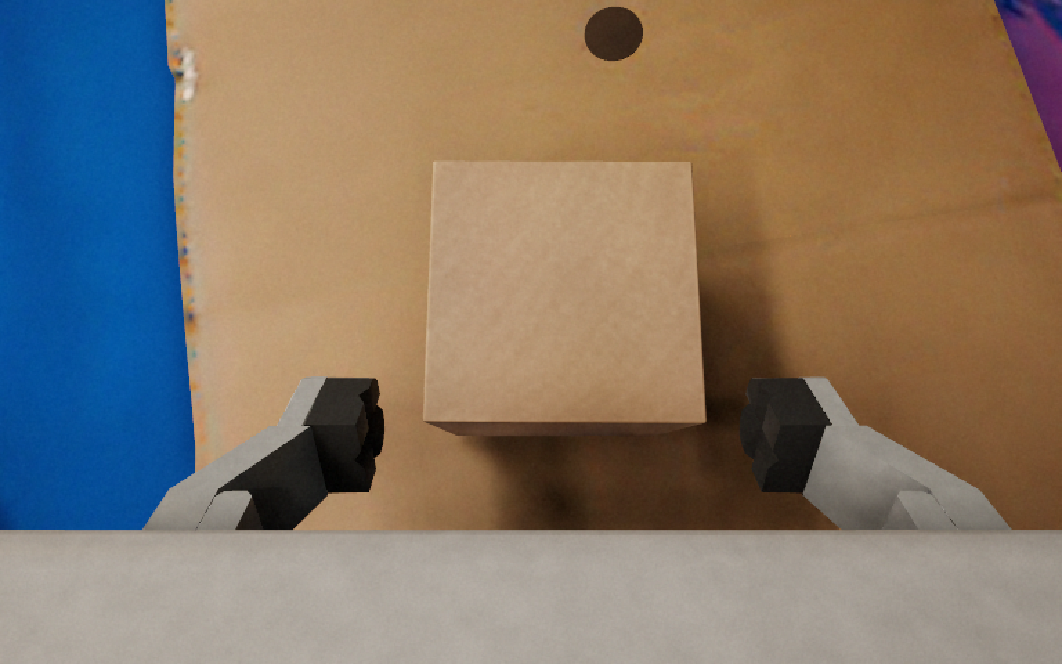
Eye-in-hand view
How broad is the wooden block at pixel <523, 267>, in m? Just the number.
0.06

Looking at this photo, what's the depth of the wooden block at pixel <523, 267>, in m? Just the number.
0.13

